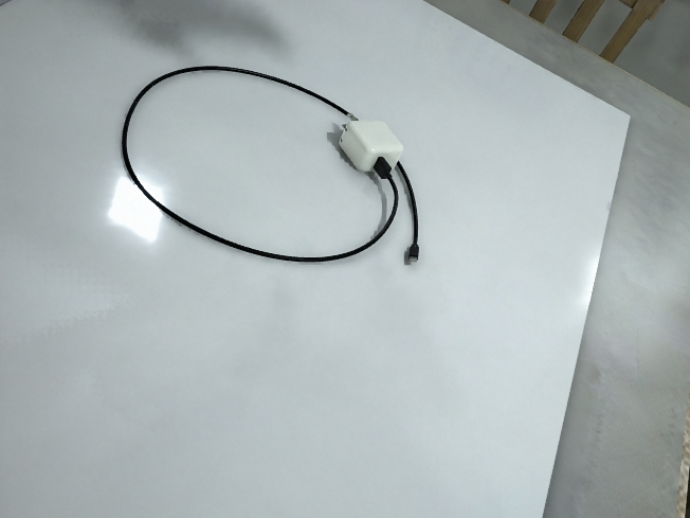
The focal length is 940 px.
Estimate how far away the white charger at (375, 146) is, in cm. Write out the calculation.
Real size ≈ 5.8 cm
Edge pixels: (340, 138), (401, 153)
Size in pixels = √((401 − 340)² + (153 − 138)²) = 63 px
Distance = focal length × real size / size in pixels = 940 × 5.8 / 63 = 86.5 cm
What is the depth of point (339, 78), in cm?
96.5
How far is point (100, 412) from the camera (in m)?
0.562
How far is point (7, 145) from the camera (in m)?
0.693
